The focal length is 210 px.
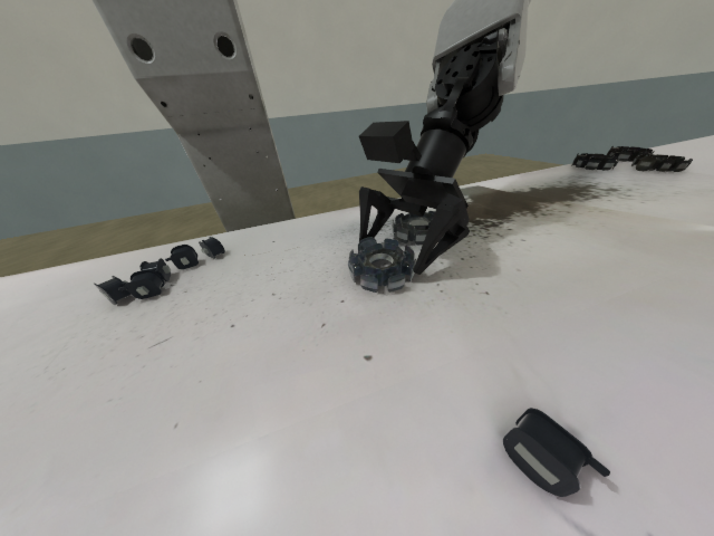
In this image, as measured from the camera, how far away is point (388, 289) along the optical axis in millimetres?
241

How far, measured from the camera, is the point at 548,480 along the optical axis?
10.7cm

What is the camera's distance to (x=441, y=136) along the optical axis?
0.759 feet

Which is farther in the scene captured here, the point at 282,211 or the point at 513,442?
the point at 282,211

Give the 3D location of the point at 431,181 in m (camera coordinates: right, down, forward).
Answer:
(0.079, -0.092, 0.223)

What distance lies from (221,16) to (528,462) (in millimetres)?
623

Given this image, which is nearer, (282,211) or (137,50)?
(137,50)

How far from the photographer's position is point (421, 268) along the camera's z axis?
243 mm

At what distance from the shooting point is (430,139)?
0.778 feet

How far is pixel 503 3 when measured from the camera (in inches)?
8.70

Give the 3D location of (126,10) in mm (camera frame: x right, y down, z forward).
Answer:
(-329, -367, 299)

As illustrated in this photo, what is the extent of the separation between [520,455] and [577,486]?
0.023 metres

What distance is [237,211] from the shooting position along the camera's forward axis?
1.775ft

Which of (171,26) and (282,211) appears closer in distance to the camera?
(171,26)

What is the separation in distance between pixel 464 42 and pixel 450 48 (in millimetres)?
16

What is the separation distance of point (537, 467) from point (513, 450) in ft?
0.037

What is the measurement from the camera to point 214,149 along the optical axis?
0.459 meters
